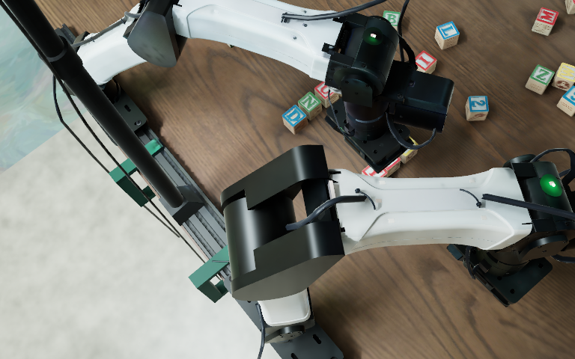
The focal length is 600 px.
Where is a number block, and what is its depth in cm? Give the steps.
Position in the image: (479, 106)
Edge pixels: (477, 95), (477, 120)
Size in the image = 120 − 95 = 25 px
Physical size ≈ 4.0 cm
Depth = focal length × physical size / size in the image = 600 × 4.0 / 25 = 96.0 cm
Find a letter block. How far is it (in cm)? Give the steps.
Position in the image: (291, 120)
Edge pixels: (286, 111), (303, 127)
Size in the image = √((303 − 286)² + (127 − 111)²) = 23 px
Physical size ≈ 4.0 cm
Depth = focal length × physical size / size in the image = 600 × 4.0 / 23 = 104.3 cm
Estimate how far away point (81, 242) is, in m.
1.787
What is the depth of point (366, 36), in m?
0.634
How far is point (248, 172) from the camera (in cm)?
99.8
